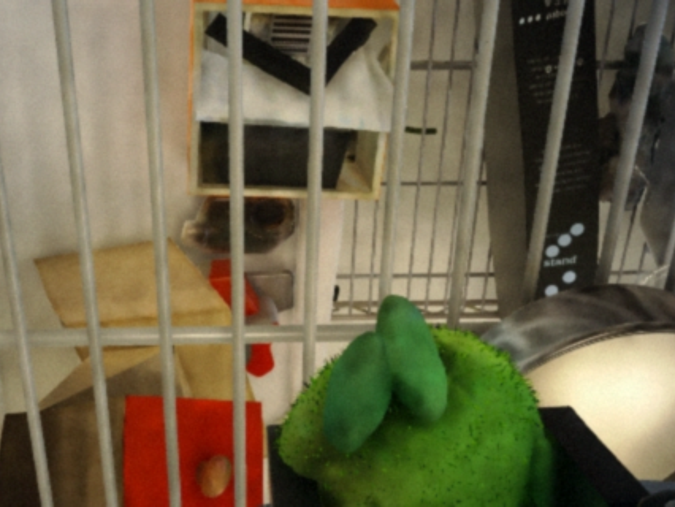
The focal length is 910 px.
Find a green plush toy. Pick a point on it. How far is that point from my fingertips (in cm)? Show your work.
Where the fingertips would meet: pixel (416, 460), depth: about 16.9 cm
Green plush toy: pixel (449, 420), depth: about 13.9 cm
Ahead = object depth - fingertip depth = 13.9 - 16.9 = -3.0 cm
Right of the fingertips: about 0.0 cm
Down from the fingertips: about -1.3 cm
Straight-line distance = sqrt(ahead^2 + right^2 + down^2) = sqrt((-3.0)^2 + 0.0^2 + (-1.3)^2) = 3.3 cm
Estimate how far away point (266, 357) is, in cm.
73.0
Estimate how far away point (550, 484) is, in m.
0.145
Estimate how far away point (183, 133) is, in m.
0.676
